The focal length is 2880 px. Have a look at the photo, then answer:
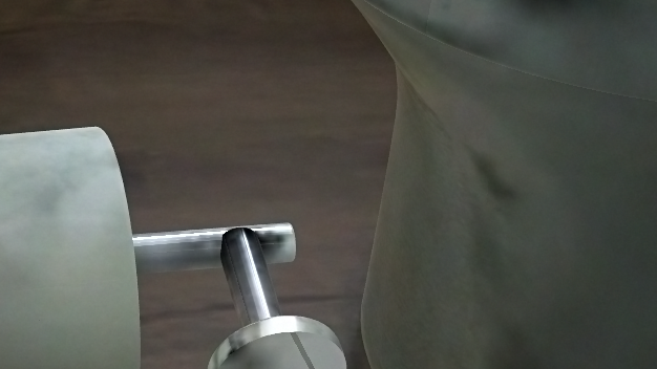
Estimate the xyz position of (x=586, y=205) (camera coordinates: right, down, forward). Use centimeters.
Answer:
(13.9, 1.2, 155.0)

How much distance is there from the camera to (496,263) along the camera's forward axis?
1.60 meters

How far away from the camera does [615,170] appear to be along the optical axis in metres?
1.52

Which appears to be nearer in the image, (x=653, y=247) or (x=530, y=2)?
(x=530, y=2)

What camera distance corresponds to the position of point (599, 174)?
5.001 ft

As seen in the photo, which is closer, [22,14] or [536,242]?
[536,242]

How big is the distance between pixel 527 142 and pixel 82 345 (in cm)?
52.3

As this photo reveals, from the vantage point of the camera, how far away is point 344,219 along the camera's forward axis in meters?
1.83

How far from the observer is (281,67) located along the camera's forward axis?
6.342 ft

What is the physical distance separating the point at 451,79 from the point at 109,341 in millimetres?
479

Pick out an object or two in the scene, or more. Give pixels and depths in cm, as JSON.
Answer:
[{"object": "toilet paper roll", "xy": [2, 354], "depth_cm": 101.9}]

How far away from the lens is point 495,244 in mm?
1588

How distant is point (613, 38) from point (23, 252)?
443 mm

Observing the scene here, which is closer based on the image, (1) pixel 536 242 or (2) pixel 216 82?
(1) pixel 536 242

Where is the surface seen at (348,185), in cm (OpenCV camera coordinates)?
(1.3, 0.0, 185.7)

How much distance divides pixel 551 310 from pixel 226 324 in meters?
0.24

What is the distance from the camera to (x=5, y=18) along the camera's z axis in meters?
1.94

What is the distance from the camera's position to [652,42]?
1375 mm
